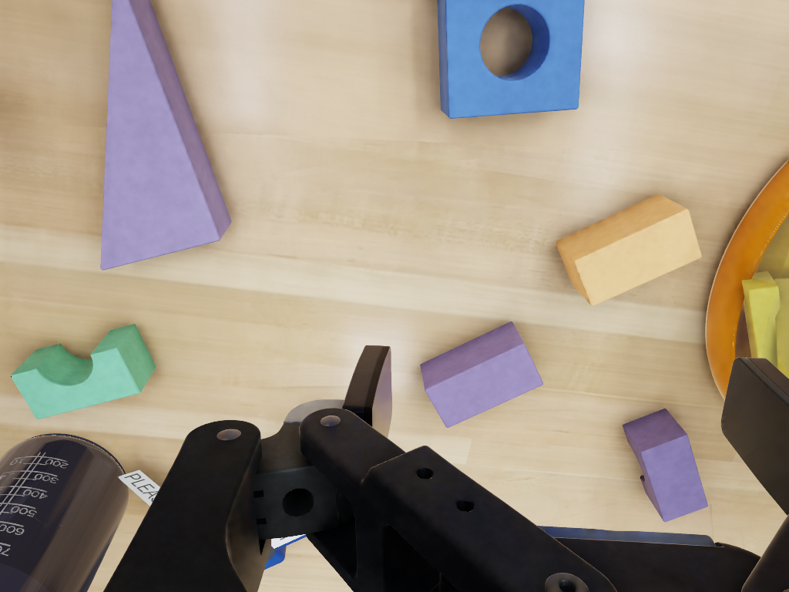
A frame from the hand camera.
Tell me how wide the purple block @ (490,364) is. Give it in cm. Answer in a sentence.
To fit around the purple block @ (490,364), the fingers should spread 5.0 centimetres.
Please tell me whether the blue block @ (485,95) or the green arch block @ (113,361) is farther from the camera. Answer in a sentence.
Between the blue block @ (485,95) and the green arch block @ (113,361), the greater distance from the camera belongs to the green arch block.
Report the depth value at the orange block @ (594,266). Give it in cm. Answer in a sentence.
In camera coordinates, the orange block @ (594,266) has a depth of 37.8 centimetres.
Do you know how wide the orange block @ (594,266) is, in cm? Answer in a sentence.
The span of the orange block @ (594,266) from edge to edge is 5.2 centimetres.
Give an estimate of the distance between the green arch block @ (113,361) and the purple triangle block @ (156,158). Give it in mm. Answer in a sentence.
Measured in 3D, the distance from the green arch block @ (113,361) to the purple triangle block @ (156,158) is 139 millimetres.
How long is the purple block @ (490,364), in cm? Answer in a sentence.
The object referred to as the purple block @ (490,364) is roughly 7.4 centimetres long.
